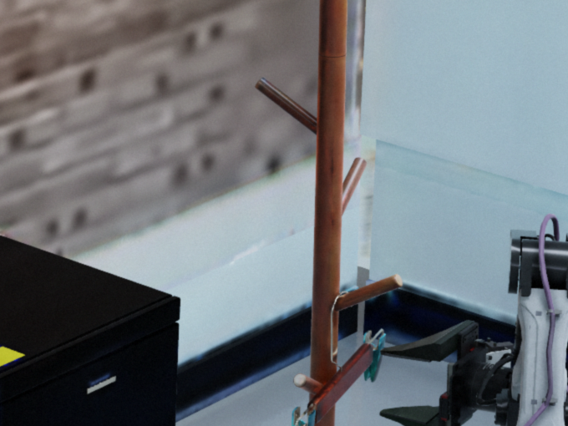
(1) Can you tell how far pixel (326, 223) is from the camera, in feet? Leave out the unit.
Solution: 13.1
(2) At what distance from the camera does pixel (427, 347) appear, in feet? Leave out the unit.
Solution: 13.3
(3) how far away is pixel (462, 325) from pixel (148, 393)
(in feet) Leave out the unit.
Solution: 3.6
(4) What distance is pixel (424, 349) from the camera at, in feet? Leave out the unit.
Solution: 13.3
